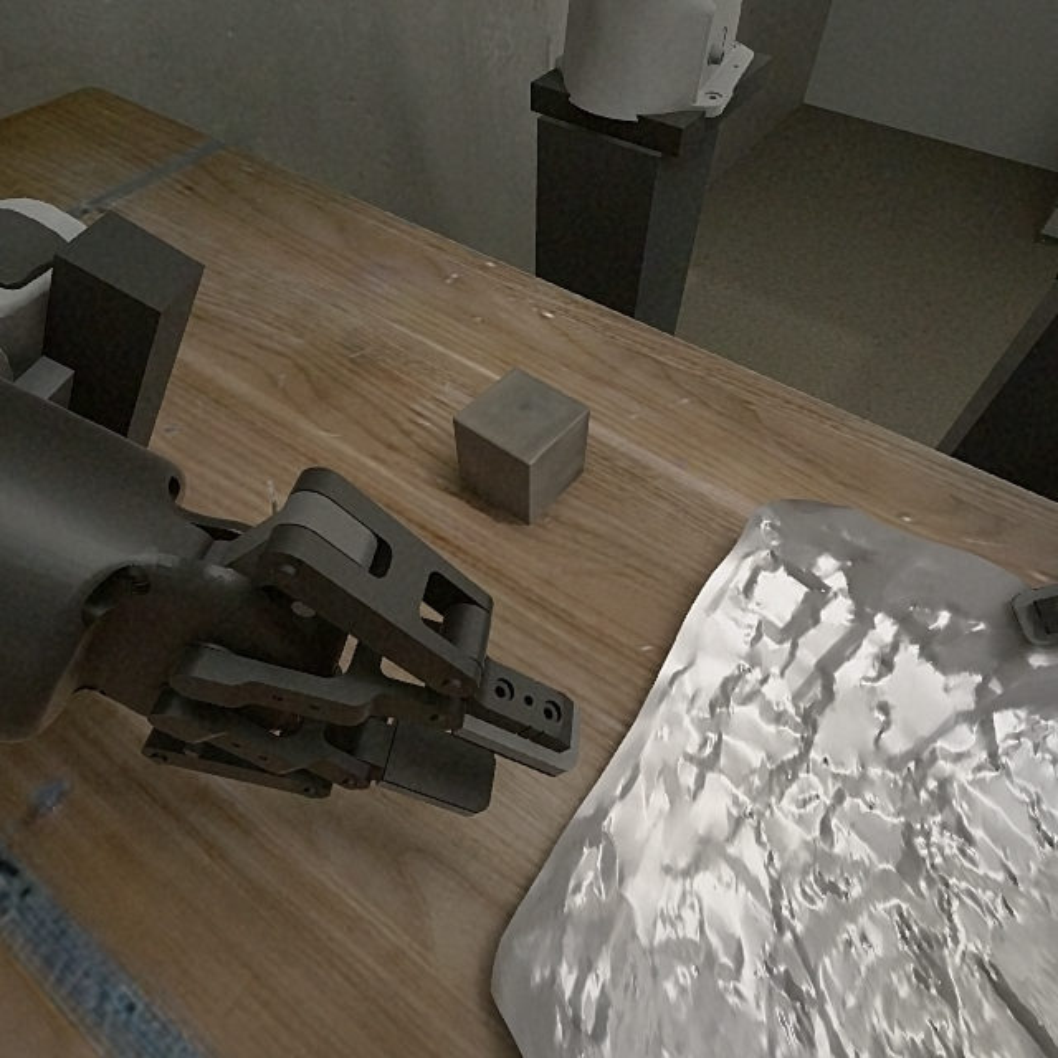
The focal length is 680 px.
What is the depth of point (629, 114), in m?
0.634
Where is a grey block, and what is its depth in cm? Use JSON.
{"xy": [513, 465], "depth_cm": 35.0}
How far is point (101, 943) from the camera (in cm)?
26.4
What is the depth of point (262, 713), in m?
0.182
